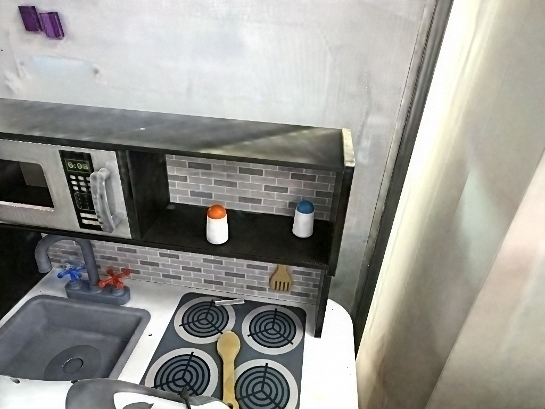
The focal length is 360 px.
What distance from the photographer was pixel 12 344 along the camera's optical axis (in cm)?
67.2

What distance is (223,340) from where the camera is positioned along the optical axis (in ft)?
2.159

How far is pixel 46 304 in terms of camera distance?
72.5 cm

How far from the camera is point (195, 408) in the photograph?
0.415m

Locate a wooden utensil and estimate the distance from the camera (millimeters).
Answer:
(224, 346), 644 millimeters

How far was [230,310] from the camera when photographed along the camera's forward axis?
729 mm

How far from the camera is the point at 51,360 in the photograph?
0.690 metres

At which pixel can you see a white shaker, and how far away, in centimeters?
(304, 217), 57.7 centimeters

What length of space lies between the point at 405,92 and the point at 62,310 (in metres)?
0.820

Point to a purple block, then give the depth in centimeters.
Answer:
(33,24), 78.3 centimeters

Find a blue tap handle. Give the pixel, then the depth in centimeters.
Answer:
(72,272), 71.6 centimeters

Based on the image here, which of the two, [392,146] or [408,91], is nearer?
[408,91]

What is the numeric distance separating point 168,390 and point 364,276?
2.009ft

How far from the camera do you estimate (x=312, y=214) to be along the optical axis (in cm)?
58.0

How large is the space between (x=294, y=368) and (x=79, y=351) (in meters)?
0.422

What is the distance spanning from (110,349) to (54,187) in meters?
0.356

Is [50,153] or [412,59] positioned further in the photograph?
[412,59]

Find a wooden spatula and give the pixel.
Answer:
[277,279]

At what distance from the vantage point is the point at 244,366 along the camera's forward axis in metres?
0.622

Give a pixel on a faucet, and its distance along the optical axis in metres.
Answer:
(41,249), 0.630 metres

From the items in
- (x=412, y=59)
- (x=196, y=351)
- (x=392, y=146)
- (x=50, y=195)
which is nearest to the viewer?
(x=50, y=195)

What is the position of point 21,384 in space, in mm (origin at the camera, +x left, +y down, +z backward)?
(206, 147, -297)

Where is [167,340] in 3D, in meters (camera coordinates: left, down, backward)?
(0.190, 0.246, -0.661)
